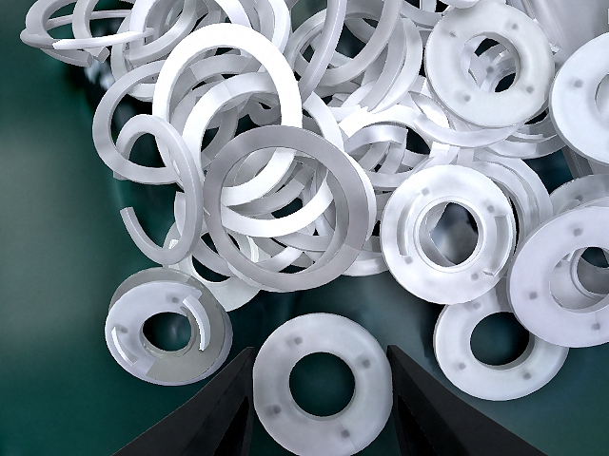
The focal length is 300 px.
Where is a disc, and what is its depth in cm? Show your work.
Pixel: (368, 411)
Edge pixels: (253, 384), (391, 384)
Size in the image = 391 − 253 = 138 px
Actual size ≈ 4.4 cm
Distance from the camera = focal length × actual size / size in the image = 300 × 4.4 / 138 = 9.6 cm
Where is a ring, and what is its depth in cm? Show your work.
Pixel: (355, 224)
Edge pixels: (224, 146), (347, 268)
Size in the image = √((347 − 224)² + (268 − 146)²) = 173 px
Actual size ≈ 5.1 cm
Distance from the camera = focal length × actual size / size in the image = 300 × 5.1 / 173 = 8.8 cm
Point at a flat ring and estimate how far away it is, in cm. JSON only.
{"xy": [203, 36], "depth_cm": 8.5}
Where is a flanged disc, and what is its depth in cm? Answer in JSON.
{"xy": [147, 294], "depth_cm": 10.6}
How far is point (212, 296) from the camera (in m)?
0.108
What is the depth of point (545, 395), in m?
0.111
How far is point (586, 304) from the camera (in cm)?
10.1
